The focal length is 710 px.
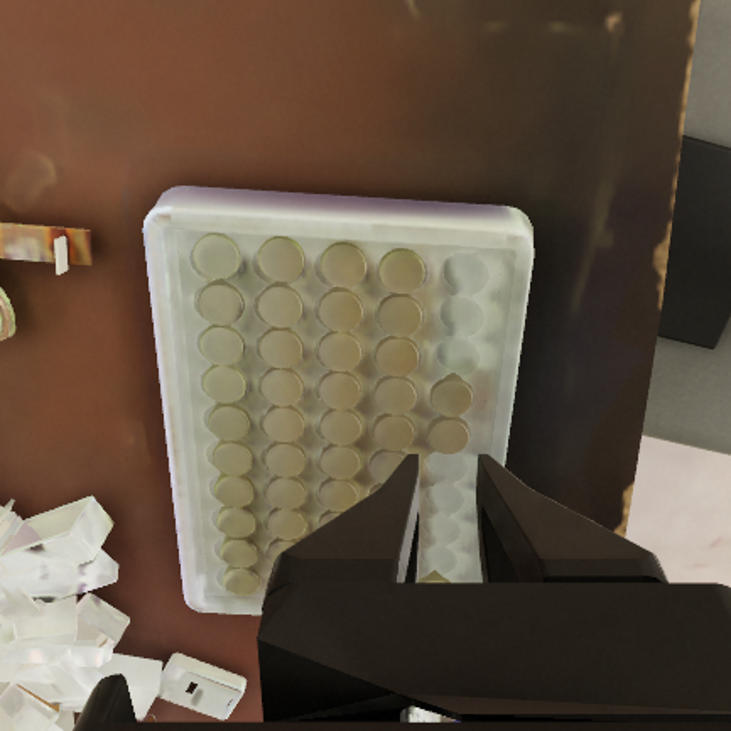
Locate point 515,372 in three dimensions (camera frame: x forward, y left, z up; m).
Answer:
(0.182, -0.039, -0.002)

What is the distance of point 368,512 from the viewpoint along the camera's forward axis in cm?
13.2

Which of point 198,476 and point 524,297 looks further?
point 198,476

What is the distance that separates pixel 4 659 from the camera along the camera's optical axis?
0.738 ft

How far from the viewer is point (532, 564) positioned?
11.2 cm

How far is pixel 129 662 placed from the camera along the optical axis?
0.248 metres

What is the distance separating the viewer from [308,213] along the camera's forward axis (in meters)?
0.170

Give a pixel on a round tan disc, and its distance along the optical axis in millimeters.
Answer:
(443, 439), 193 millimeters

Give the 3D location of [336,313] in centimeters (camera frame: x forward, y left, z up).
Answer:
(17.8, 0.7, 1.3)

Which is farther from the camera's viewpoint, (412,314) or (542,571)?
(412,314)

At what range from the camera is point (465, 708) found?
3.40 inches

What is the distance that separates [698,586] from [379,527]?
0.051 metres

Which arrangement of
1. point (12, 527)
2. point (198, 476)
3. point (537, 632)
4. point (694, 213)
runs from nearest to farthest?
point (537, 632) → point (198, 476) → point (12, 527) → point (694, 213)

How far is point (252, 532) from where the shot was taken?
0.705ft

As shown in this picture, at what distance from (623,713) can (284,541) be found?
14.1cm

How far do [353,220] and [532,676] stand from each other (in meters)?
0.109

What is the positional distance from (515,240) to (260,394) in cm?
7.9

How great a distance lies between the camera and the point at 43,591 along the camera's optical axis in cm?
23.0
